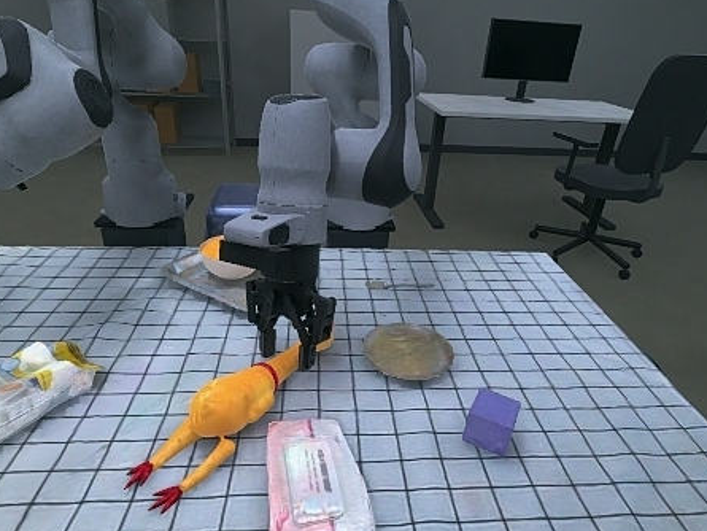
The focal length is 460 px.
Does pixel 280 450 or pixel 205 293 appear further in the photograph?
pixel 205 293

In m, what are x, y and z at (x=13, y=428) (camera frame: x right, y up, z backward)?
(-0.377, -0.180, -0.521)

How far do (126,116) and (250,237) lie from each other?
0.61 m

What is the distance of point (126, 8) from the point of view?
0.85 m

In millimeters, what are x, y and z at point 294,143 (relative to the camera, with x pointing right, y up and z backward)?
(-67, 138, -530)

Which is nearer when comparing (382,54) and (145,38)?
(382,54)

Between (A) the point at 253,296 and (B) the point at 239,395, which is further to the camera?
(A) the point at 253,296

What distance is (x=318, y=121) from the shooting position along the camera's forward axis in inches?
21.20

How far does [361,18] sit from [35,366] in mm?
587

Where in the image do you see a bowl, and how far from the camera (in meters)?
[227,272], 0.816 meters

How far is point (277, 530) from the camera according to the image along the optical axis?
1.405 ft

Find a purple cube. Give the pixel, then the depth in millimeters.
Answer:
(499, 409), 536 millimeters

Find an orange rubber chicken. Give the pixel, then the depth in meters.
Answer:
(227, 395), 0.516 meters

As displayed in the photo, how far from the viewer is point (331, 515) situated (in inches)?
17.11

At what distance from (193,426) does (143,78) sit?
0.72m

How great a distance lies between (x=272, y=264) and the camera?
51.5 centimetres

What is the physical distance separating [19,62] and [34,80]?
23 millimetres

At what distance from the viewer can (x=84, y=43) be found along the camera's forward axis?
0.68m

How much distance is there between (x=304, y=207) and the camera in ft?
1.80

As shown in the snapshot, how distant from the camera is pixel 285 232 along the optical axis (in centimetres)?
53.4
